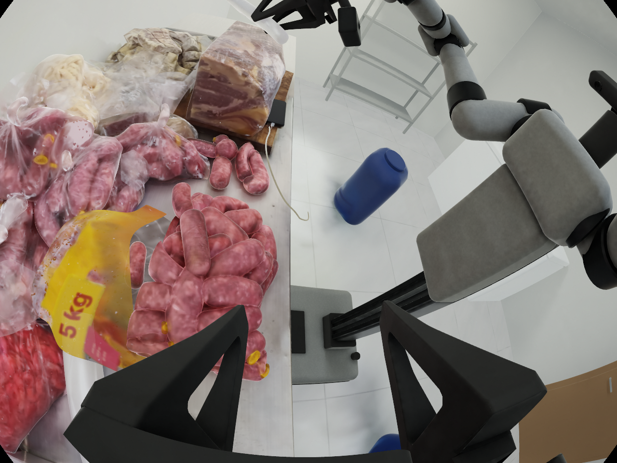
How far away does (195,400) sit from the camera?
1.042 feet

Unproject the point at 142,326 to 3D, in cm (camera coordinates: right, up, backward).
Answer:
(-21.6, -12.3, -27.2)

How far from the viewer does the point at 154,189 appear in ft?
1.550

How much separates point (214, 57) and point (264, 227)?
39.7 centimetres

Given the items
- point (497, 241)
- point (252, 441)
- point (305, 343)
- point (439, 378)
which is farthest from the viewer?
point (305, 343)

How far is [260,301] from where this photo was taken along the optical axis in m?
0.353

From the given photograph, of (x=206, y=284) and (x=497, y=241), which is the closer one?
(x=206, y=284)

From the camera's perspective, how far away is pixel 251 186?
1.781 ft

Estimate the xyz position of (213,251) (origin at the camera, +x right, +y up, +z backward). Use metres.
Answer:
(-0.138, -0.029, -0.358)

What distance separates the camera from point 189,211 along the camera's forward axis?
35.9 centimetres

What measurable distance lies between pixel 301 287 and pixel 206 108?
0.910 m

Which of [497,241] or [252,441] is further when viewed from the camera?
[497,241]

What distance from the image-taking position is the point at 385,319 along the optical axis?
0.103 m

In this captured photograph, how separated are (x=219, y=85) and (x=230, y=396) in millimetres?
603

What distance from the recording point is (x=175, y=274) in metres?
0.314

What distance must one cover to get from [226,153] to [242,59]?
0.760 ft

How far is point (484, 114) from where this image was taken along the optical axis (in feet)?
1.151

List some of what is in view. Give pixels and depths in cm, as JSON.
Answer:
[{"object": "pink sausage", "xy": [195, 251], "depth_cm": 33.0}]
